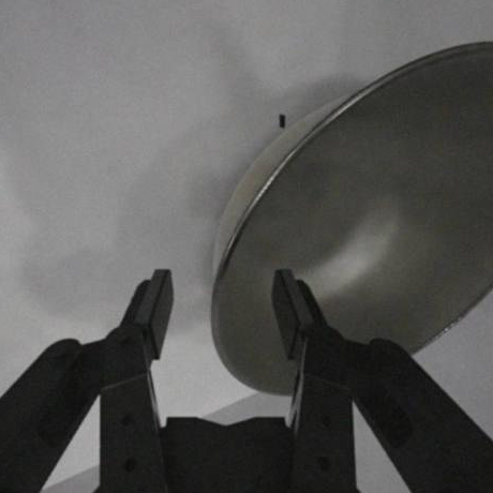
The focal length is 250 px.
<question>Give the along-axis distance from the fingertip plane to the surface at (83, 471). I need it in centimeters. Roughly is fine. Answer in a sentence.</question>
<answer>In the gripper's forward direction, the gap from the tips to the surface at (83, 471) measures 3 cm.</answer>
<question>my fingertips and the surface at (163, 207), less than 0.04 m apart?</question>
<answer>No</answer>
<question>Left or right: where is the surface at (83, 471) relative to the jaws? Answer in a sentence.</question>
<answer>To grasp the surface at (83, 471), the jaws have to slide left.</answer>
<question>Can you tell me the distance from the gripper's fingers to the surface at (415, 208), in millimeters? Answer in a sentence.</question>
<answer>Right now, the surface at (415, 208) is 193 mm from the gripper tips.</answer>
